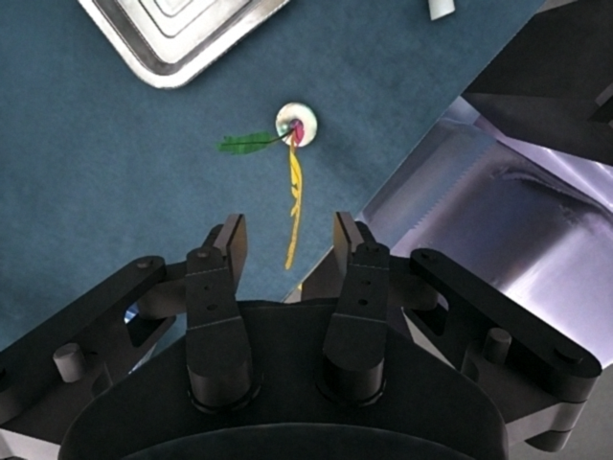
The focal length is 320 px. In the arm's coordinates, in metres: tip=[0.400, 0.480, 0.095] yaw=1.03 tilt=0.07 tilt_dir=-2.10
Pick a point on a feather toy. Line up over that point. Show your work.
Feather toy: at (303, 124)
Where the gripper would land: (296, 197)
Error right in the picture ≈ -0.001 m
Error up in the picture ≈ 0.032 m
Picture right, in the arm's axes = (cos(yaw), sin(yaw)) = (cos(1.03), sin(1.03)) = (0.515, 0.857)
Picture up, in the arm's axes = (-sin(yaw), cos(yaw)) = (-0.857, 0.515)
Move = error right · picture right + error up · picture up = -0.001 · (0.515, 0.857) + 0.032 · (-0.857, 0.515) = (-0.028, 0.016) m
Goal = tip + move = (0.400, 0.480) + (-0.028, 0.016) = (0.372, 0.496) m
Distance to move = √((-0.028)² + 0.016²) = 0.032 m
Lined up already (within 0.02 m)? 0.032 ≥ 0.02, so no
